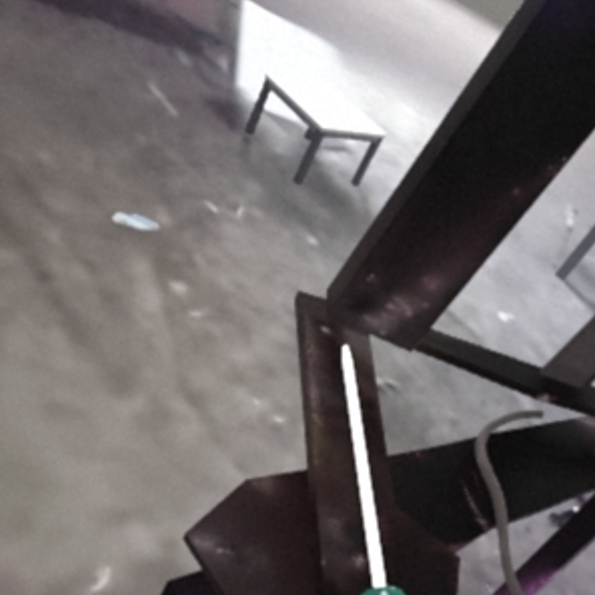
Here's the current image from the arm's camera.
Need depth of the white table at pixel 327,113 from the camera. ~190.1 centimetres
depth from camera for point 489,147 ~31.7 centimetres
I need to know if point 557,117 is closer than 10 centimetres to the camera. No
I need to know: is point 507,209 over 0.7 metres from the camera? No
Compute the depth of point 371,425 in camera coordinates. ~32.3 centimetres
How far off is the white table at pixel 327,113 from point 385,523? ~171.1 centimetres
